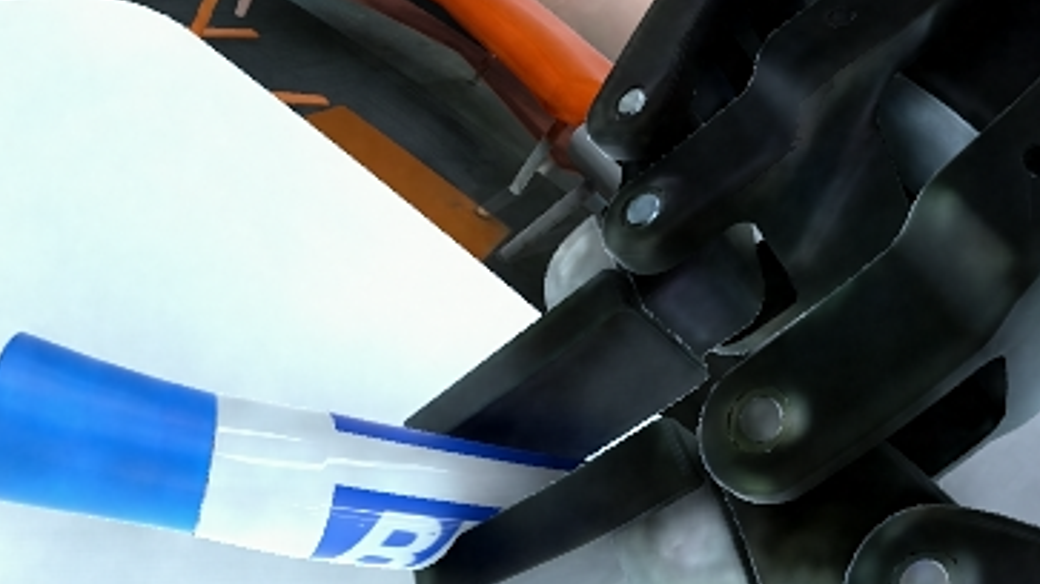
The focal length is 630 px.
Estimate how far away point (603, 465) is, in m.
0.06
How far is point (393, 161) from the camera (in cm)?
162.0
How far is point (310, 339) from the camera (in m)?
0.13
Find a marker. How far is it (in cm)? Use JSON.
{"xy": [428, 493], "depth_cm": 6.6}
